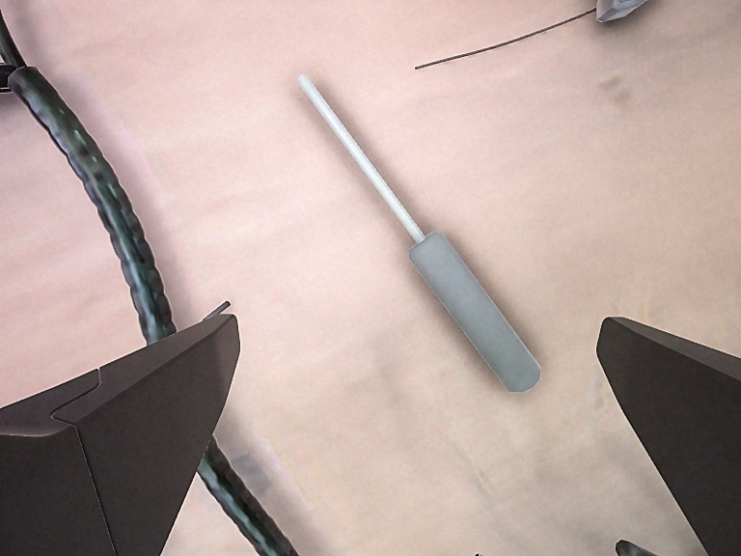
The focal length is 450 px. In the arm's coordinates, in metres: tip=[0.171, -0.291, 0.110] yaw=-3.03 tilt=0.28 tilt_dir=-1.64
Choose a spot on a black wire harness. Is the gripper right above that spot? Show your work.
Black wire harness: at (155, 306)
Going straight down, the gripper lands at: (390, 290)
Error right in the image: about -0.090 m
Error up in the image: about -0.005 m
Image right, in the arm's axes = (cos(yaw), sin(yaw)) = (cos(-3.03), sin(-3.03)) = (-0.994, -0.111)
Image up, in the arm's axes = (-sin(yaw), cos(yaw)) = (0.111, -0.994)
Move = error right * image right + error up * image up = -0.090 * (-0.994, -0.111) + (-0.005) * (0.111, -0.994) = (0.089, 0.015) m
New position = tip + move = (0.171, -0.291) + (0.089, 0.015) = (0.260, -0.276) m
Length of the move = sqrt(0.089^2 + 0.015^2) = 0.090 m
Lined up (within 0.02 m)? 0.090 >= 0.02, so no
